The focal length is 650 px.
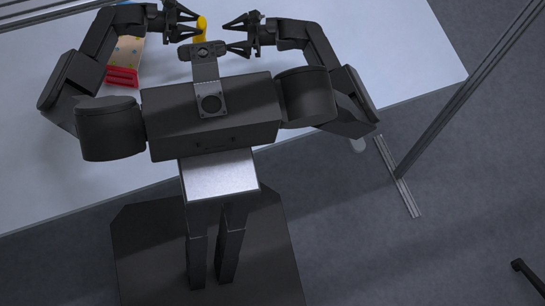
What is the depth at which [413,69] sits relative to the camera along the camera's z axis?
2.030 m

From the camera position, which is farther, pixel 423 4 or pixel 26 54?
pixel 423 4

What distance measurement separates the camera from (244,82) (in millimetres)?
1278

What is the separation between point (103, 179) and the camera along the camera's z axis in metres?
1.779

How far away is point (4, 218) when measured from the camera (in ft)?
5.607

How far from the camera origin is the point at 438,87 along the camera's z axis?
2014mm

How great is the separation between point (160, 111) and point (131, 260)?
1.086 metres

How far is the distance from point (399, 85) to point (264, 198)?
0.649 m

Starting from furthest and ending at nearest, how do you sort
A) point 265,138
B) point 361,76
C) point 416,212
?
point 416,212
point 361,76
point 265,138

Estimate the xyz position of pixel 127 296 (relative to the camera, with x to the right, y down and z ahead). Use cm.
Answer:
(-48.1, 47.5, 214.3)

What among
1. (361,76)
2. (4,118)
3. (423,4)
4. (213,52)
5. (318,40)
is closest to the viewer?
(213,52)

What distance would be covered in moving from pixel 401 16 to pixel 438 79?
0.248 metres

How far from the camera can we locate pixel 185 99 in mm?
1250

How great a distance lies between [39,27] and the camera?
194.0 centimetres

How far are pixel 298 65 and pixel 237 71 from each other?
19.1cm

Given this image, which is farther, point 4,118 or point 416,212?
point 416,212

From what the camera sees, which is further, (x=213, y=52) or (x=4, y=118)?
(x=4, y=118)

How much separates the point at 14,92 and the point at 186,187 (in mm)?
822

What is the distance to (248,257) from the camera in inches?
88.18

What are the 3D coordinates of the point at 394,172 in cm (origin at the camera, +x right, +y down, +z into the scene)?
(50.4, 8.0, 268.2)

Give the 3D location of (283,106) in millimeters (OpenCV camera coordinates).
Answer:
(21, -93, 1301)

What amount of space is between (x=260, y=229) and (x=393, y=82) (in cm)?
69.8

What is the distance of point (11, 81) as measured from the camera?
6.109ft
